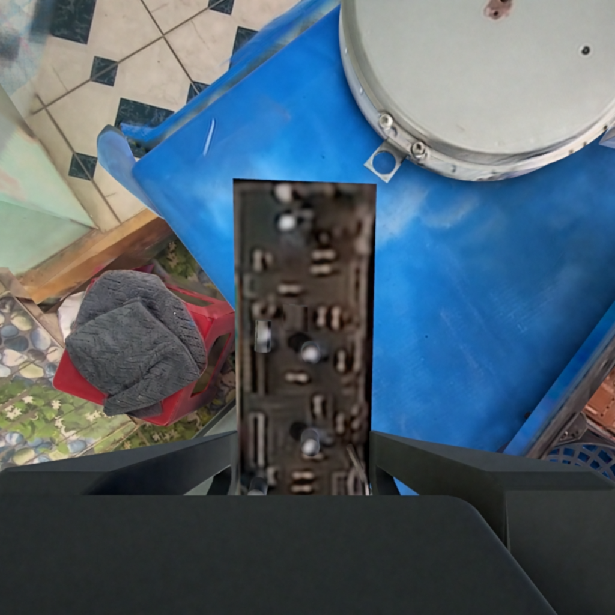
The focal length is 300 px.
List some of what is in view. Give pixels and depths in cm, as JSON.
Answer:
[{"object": "long dark circuit board", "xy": [322, 283], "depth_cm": 10.6}, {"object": "grey towel", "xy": [125, 333], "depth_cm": 53.0}]

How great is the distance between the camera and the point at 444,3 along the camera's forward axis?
0.173 meters

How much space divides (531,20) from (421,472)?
0.825 feet

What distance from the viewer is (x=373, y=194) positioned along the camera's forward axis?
10.4 cm

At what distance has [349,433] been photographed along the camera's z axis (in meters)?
0.109

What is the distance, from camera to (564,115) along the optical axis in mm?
178

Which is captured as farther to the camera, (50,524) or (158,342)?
(158,342)

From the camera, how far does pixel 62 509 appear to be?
37mm

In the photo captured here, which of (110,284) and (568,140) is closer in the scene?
(568,140)

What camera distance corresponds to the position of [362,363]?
4.24 inches

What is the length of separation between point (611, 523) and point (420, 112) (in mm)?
199

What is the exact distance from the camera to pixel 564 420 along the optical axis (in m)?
0.179

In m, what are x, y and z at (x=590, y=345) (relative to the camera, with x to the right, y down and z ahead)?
(0.168, 0.023, 0.179)

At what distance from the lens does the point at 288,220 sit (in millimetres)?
104

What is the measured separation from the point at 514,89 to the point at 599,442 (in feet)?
0.743

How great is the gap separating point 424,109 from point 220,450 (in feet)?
0.668

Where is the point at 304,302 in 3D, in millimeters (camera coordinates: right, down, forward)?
(-1, -2, 106)

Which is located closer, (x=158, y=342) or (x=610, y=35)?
(x=610, y=35)
